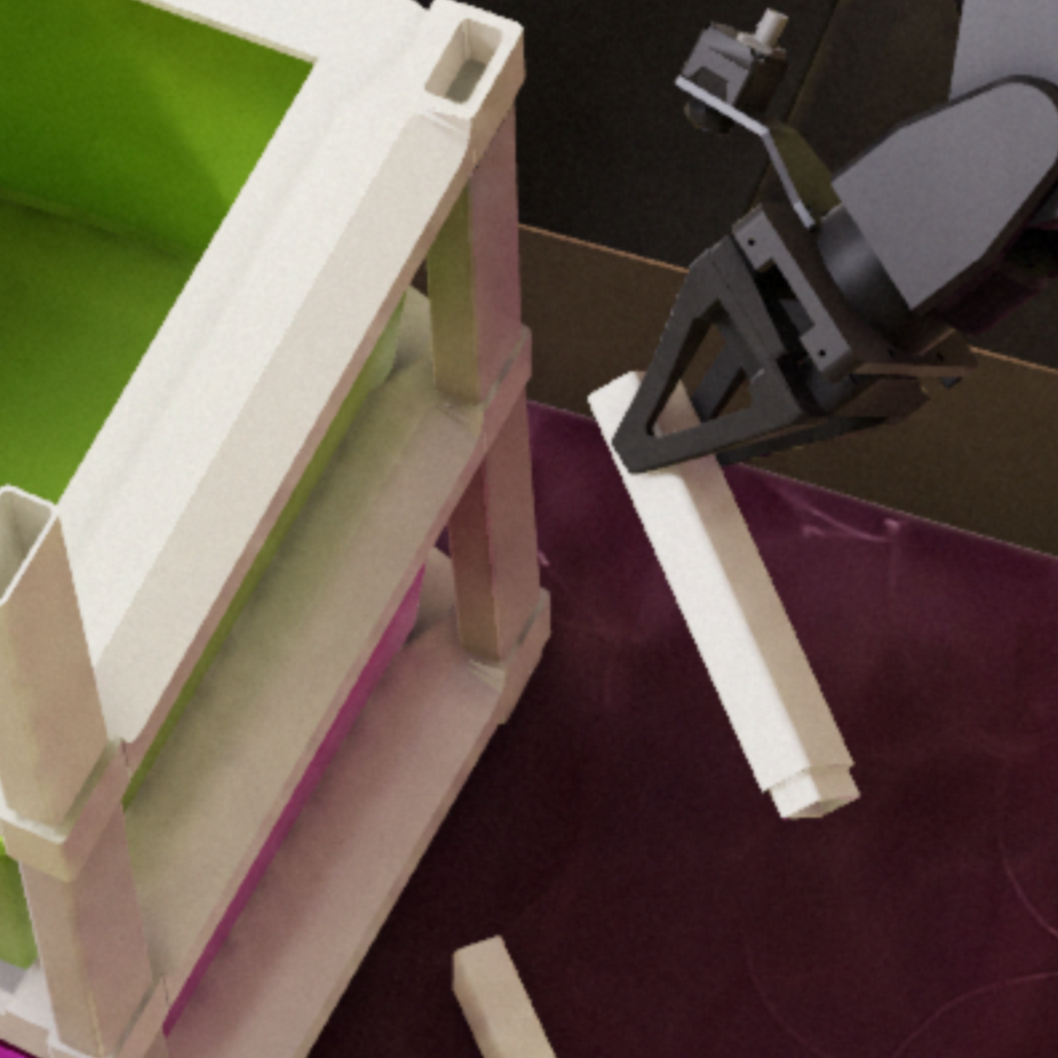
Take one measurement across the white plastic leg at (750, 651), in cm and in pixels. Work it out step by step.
True size: about 16.6 cm
Edges: (626, 374), (824, 814)
Size in the image = sqrt((824 - 626)^2 + (814 - 374)^2) = 482 px
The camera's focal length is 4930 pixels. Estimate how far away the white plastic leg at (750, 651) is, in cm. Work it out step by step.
Distance from the camera = focal length * true size / size in the image = 4930 * 16.6 / 482 = 169.8 cm
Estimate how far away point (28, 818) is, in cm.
158.5
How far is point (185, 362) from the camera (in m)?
1.671
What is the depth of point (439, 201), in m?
1.687
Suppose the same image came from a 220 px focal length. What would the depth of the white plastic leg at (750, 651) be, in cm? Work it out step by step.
Distance from the camera = focal length * true size / size in the image = 220 * 16.6 / 482 = 7.6 cm
